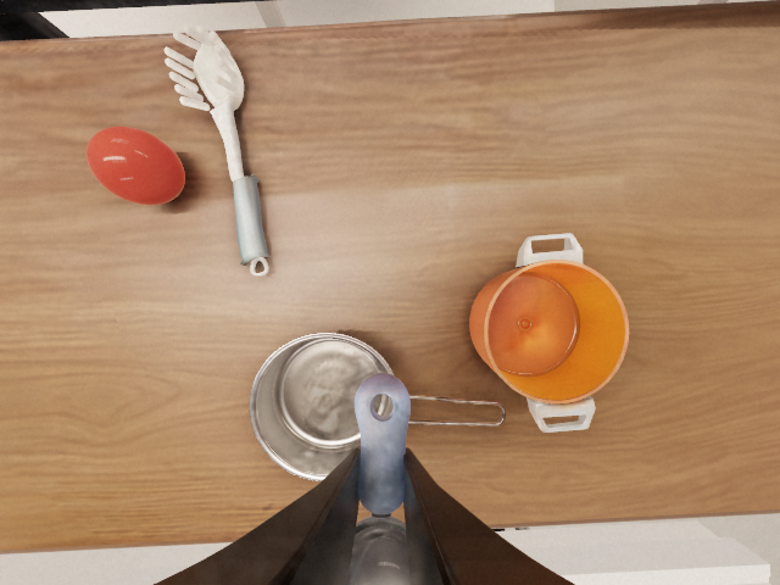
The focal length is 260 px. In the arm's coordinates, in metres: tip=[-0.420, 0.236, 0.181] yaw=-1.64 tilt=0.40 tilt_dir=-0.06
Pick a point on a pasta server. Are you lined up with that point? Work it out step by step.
Pasta server: at (210, 74)
Going straight down, the gripper lands at: (384, 380)
Gap right in the picture ≈ -0.127 m
Gap up in the picture ≈ 0.220 m
Picture right, in the arm's axes = (cos(yaw), sin(yaw)) = (cos(-1.64), sin(-1.64)) = (-0.069, -0.998)
Picture up, in the arm's axes = (-sin(yaw), cos(yaw)) = (0.998, -0.069)
Move = gap right × picture right + gap up × picture up = -0.127 × (-0.069, -0.998) + 0.220 × (0.998, -0.069) = (0.228, 0.112) m
Goal = tip + move = (-0.420, 0.236) + (0.228, 0.112) = (-0.192, 0.348) m
Distance to move = √(0.228² + 0.112²) = 0.254 m
Lined up (within 0.02 m)? 0.254 ≥ 0.02, so no
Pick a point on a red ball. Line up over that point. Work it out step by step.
Red ball: at (151, 166)
Going straight down, the gripper lands at: (384, 380)
Gap right in the picture ≈ -0.142 m
Gap up in the picture ≈ 0.142 m
Picture right, in the arm's axes = (cos(yaw), sin(yaw)) = (cos(-1.64), sin(-1.64)) = (-0.069, -0.998)
Picture up, in the arm's axes = (-sin(yaw), cos(yaw)) = (0.998, -0.069)
Move = gap right × picture right + gap up × picture up = -0.142 × (-0.069, -0.998) + 0.142 × (0.998, -0.069) = (0.152, 0.132) m
Goal = tip + move = (-0.420, 0.236) + (0.152, 0.132) = (-0.268, 0.368) m
Distance to move = √(0.152² + 0.132²) = 0.201 m
Lined up to begin with (within 0.02 m)? 0.201 ≥ 0.02, so no
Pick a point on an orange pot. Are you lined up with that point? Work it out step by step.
Orange pot: at (529, 310)
Going straight down, the gripper lands at: (384, 380)
Gap right in the picture ≈ 0.105 m
Gap up in the picture ≈ 0.052 m
Picture right, in the arm's axes = (cos(yaw), sin(yaw)) = (cos(-1.64), sin(-1.64)) = (-0.069, -0.998)
Picture up, in the arm's axes = (-sin(yaw), cos(yaw)) = (0.998, -0.069)
Move = gap right × picture right + gap up × picture up = 0.105 × (-0.069, -0.998) + 0.052 × (0.998, -0.069) = (0.045, -0.108) m
Goal = tip + move = (-0.420, 0.236) + (0.045, -0.108) = (-0.375, 0.128) m
Distance to move = √(0.045² + (-0.108)²) = 0.117 m
Lined up (within 0.02 m)? 0.117 ≥ 0.02, so no
